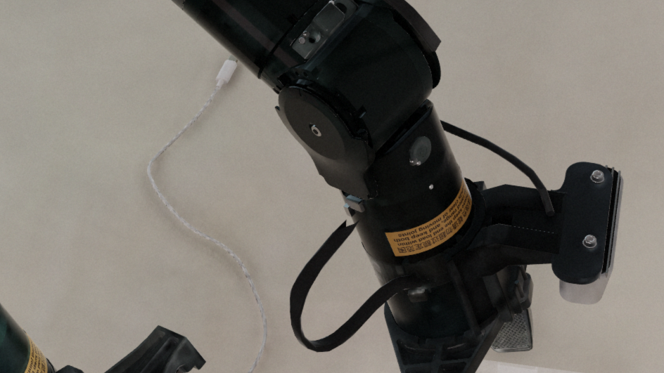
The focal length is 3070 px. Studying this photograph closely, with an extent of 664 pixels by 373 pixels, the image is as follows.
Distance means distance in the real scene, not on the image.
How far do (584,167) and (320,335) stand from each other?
0.228 meters

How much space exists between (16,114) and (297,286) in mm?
419

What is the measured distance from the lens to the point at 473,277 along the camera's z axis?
1.475 meters

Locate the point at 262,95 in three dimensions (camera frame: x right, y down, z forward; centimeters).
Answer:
(-4.1, -5.4, 181.0)

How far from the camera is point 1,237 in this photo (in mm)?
1724

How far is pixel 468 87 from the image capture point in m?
1.812

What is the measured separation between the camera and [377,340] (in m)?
1.660

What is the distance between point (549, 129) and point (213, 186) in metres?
0.200

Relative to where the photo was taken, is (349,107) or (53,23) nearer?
(349,107)

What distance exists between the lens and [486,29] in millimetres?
1851

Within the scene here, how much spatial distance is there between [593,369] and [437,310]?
18.4 centimetres

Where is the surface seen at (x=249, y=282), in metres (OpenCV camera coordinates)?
(-0.045, 0.053, 1.690)

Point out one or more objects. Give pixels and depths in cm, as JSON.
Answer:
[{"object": "thin braided cable", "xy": [231, 64], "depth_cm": 182.2}]

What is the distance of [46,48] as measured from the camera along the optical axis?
6.051ft

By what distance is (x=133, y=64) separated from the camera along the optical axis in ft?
6.012

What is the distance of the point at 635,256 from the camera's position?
170.5 cm

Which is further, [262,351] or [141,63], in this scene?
[141,63]

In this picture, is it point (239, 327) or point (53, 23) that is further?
point (53, 23)
